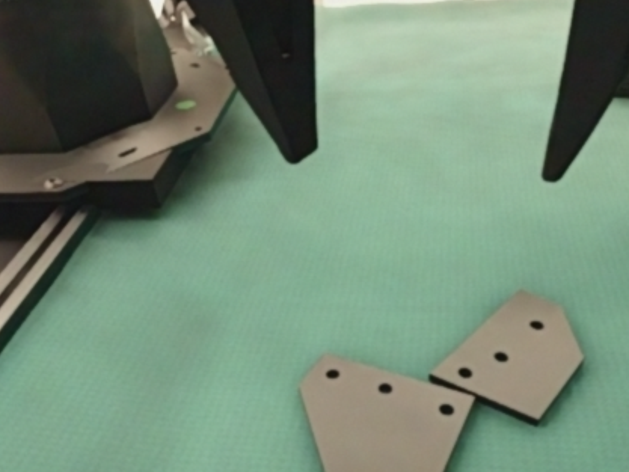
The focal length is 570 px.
The camera sees the spot at pixel x=130, y=240 at a depth of 279 mm.
As the crow flies, the plate near x=400, y=465 to the spot at pixel x=219, y=426 is 64 mm.
The plate near x=400, y=465 has a depth from the camera of 162 mm.
When the spot at pixel x=219, y=426 and the spot at pixel x=125, y=297 are compared by camera distance, the farther is the spot at pixel x=125, y=297.
Comparing how far the spot at pixel x=551, y=311 and the spot at pixel x=100, y=21 are from the camera, the farther is the spot at pixel x=100, y=21.
The spot at pixel x=516, y=260 and the spot at pixel x=125, y=297 are 171 mm apart.
The photo places the spot at pixel x=516, y=260 at a depth of 251 mm.
